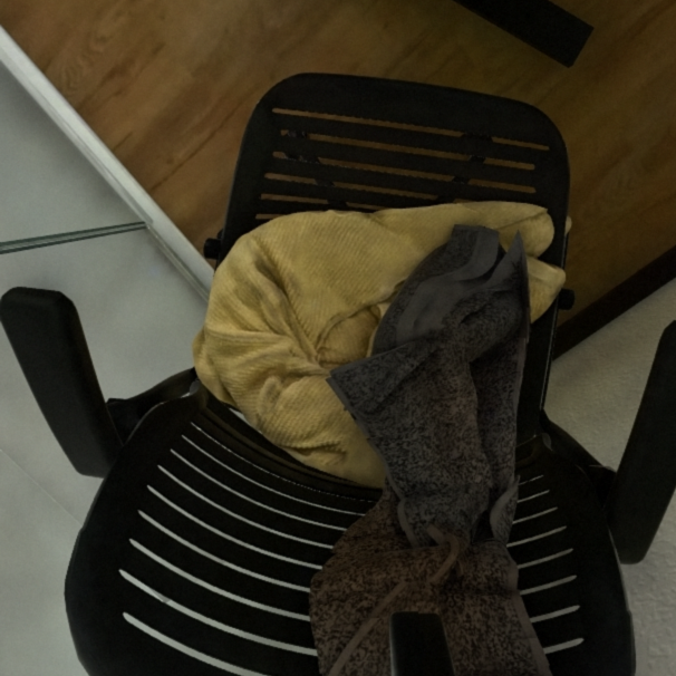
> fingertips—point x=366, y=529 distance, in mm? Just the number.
391
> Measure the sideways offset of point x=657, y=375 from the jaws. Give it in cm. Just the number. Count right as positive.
+24.7
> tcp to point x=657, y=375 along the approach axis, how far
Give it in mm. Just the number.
335
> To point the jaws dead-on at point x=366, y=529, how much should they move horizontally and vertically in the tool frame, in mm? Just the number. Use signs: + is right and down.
-4, +157
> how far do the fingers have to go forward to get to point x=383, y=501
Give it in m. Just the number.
0.376
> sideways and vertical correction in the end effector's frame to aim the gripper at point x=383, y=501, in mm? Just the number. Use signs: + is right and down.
+12, +137
